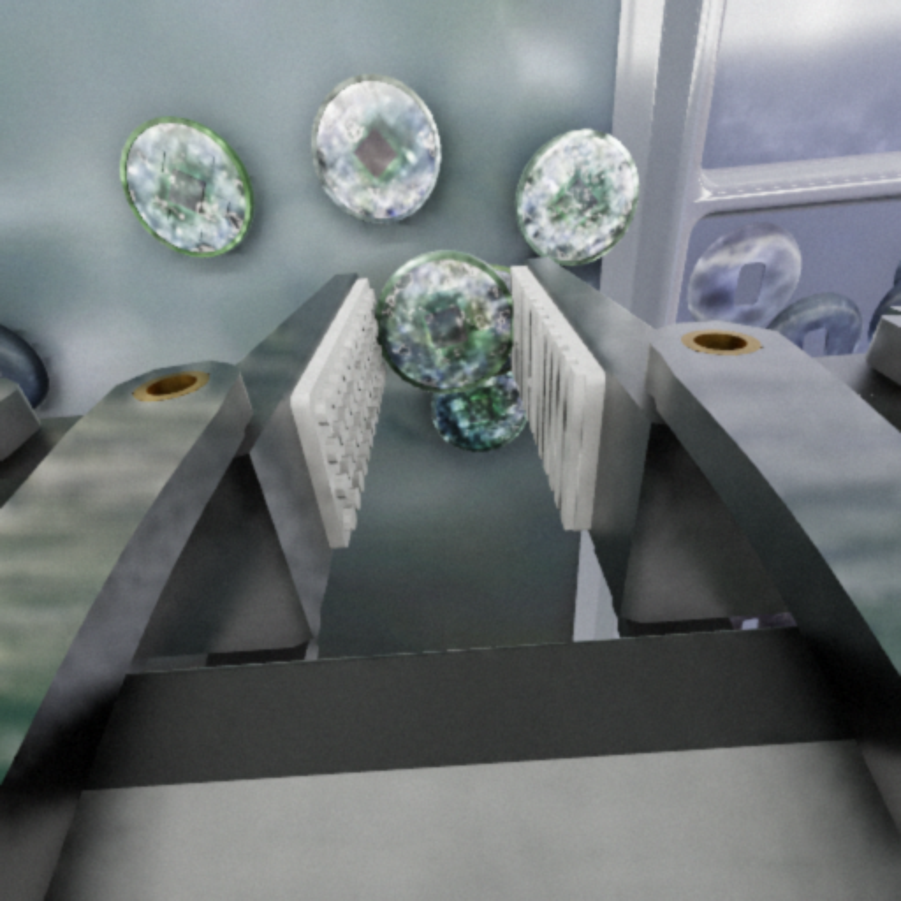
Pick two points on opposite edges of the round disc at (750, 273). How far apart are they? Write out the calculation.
True size ≈ 2.7 cm
Opposite edges: (693, 268), (798, 278)
Size in the image = sqrt((798 - 693)^2 + (278 - 268)^2) = 105 px
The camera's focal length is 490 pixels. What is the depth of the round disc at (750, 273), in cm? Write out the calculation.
Depth = focal length * true size / size in the image = 490 * 2.7 / 105 = 12.6 cm
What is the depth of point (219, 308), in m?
0.131
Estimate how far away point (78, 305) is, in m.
0.130
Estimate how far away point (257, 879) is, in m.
0.016
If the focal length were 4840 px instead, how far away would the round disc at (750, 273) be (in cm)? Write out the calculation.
Depth = focal length * true size / size in the image = 4840 * 2.7 / 105 = 124.5 cm
